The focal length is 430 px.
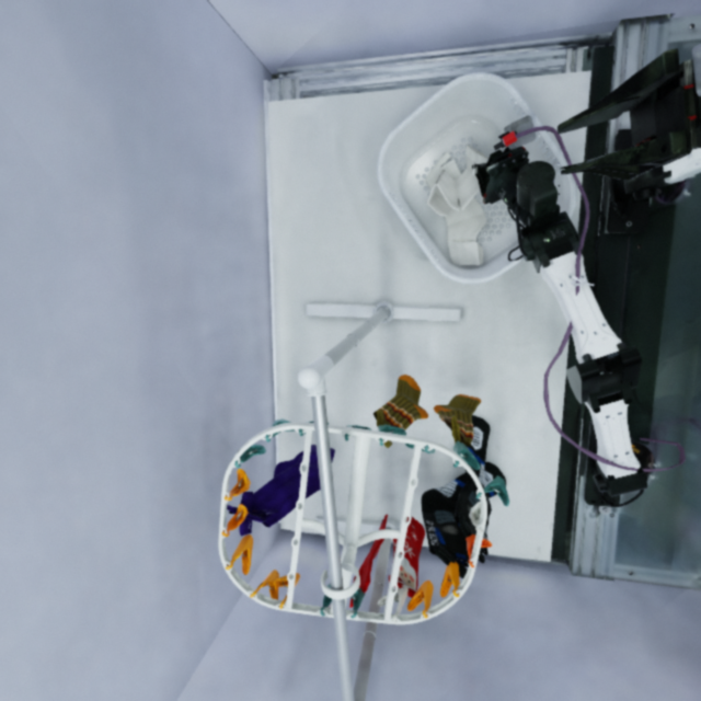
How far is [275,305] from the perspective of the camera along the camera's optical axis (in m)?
1.101

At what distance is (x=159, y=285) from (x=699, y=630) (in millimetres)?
1241

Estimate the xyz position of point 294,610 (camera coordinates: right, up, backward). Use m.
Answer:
(-0.091, -0.419, -0.696)

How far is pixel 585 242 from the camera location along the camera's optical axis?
36.85 inches

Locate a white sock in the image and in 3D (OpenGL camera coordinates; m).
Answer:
[462,188], at (0.239, 0.344, -0.922)

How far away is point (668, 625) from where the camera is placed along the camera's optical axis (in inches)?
35.43

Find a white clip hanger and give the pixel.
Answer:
(242, 456)

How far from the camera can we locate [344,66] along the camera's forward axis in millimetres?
1013

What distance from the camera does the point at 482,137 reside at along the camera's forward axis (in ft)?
3.062

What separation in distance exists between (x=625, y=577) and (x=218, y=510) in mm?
956

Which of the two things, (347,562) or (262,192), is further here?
(262,192)

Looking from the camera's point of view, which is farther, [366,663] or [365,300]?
[365,300]

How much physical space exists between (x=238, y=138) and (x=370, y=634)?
1.008 meters

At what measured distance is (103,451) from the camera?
1.904ft

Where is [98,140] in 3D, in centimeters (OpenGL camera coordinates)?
(-32.5, 27.0, -55.7)

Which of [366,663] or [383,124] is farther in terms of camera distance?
[383,124]

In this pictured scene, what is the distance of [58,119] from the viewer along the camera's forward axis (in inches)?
19.68

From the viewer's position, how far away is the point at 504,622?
0.912 m

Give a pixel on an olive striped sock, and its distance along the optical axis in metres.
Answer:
[455, 410], 0.863 metres

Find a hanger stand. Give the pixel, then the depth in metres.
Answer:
(314, 371), 0.495 metres

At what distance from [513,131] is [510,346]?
46.2 centimetres
